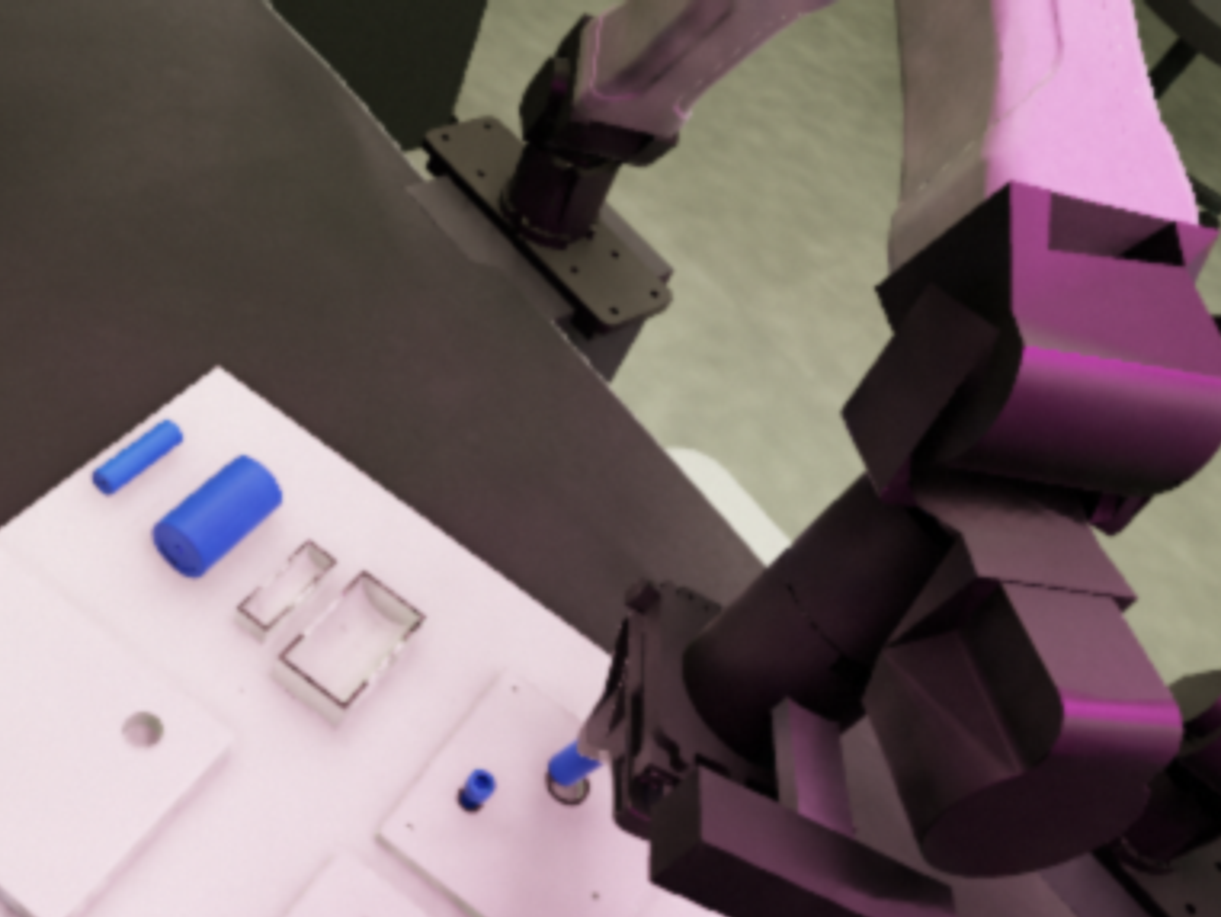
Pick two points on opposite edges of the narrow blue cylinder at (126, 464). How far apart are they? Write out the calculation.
Actual size: about 5.1 cm
Opposite edges: (96, 487), (178, 426)
Apparent size = sqrt((178 - 96)^2 + (487 - 426)^2) = 102 px
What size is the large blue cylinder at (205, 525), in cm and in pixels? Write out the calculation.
Actual size: about 6.5 cm
Opposite edges: (166, 560), (268, 469)
Apparent size = sqrt((268 - 166)^2 + (560 - 469)^2) = 137 px
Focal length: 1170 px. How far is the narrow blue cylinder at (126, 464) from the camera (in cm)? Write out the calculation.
Distance from the camera = focal length * actual size / apparent size = 1170 * 5.1 / 102 = 58.5 cm
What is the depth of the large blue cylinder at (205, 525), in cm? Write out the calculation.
Distance from the camera = focal length * actual size / apparent size = 1170 * 6.5 / 137 = 55.5 cm
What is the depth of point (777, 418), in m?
1.907
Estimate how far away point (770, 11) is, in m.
0.518
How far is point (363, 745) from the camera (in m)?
0.535
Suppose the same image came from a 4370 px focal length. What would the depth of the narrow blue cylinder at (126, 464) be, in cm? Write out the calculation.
Distance from the camera = focal length * actual size / apparent size = 4370 * 5.1 / 102 = 218.5 cm
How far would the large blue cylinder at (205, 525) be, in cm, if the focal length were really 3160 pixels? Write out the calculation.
Distance from the camera = focal length * actual size / apparent size = 3160 * 6.5 / 137 = 149.9 cm
